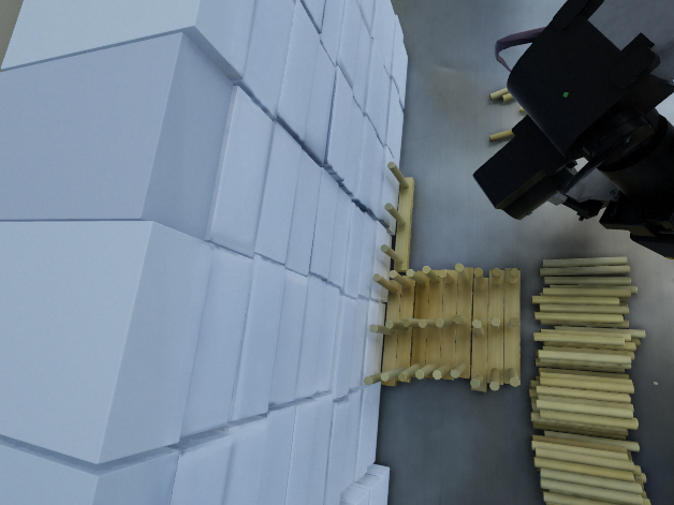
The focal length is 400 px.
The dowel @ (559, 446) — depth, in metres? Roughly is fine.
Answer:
around 0.42 m
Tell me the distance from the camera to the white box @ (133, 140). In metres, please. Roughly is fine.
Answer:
around 0.18 m
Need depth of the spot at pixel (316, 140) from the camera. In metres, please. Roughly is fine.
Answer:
around 0.32 m
